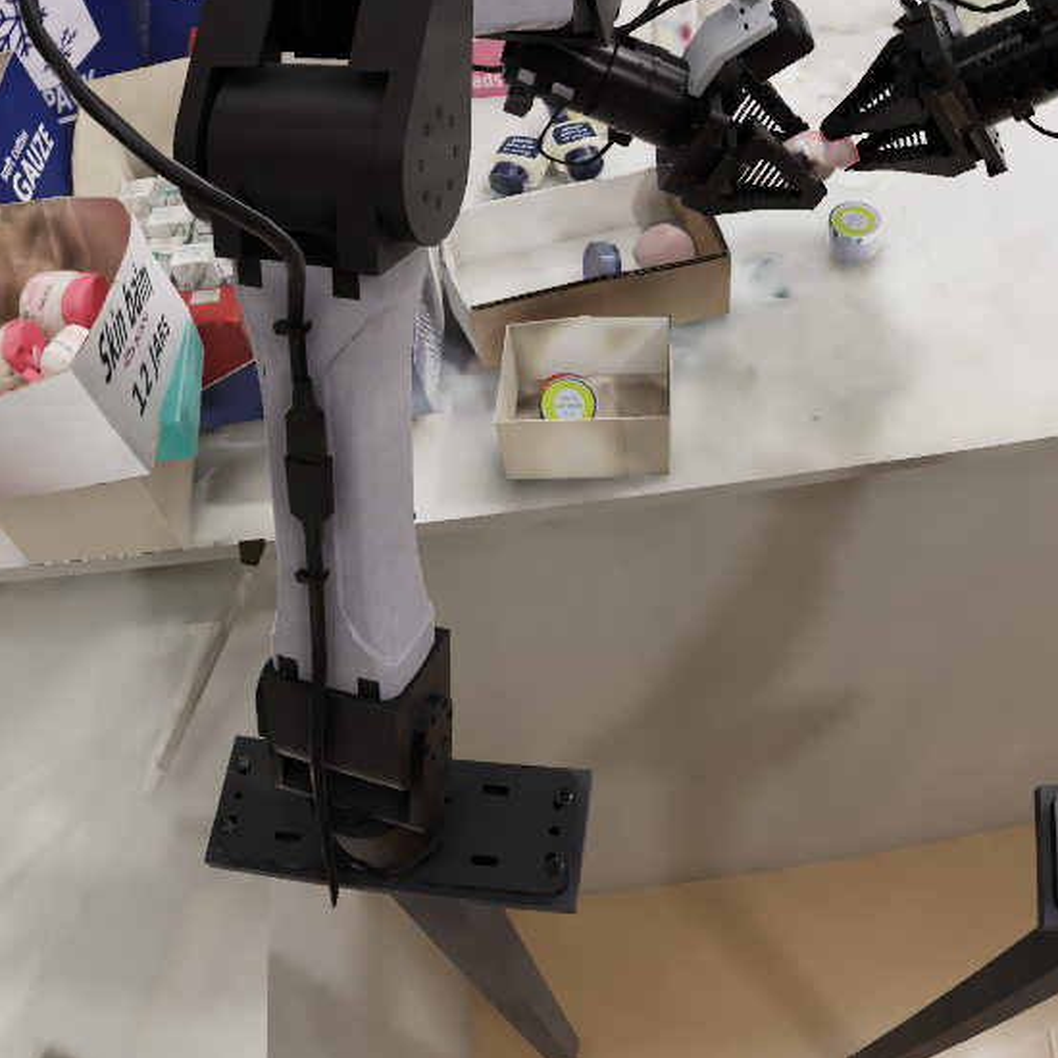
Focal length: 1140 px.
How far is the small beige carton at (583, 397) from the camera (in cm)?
74.1
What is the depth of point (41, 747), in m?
0.760
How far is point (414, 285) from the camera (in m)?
0.423
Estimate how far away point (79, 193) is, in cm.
76.8
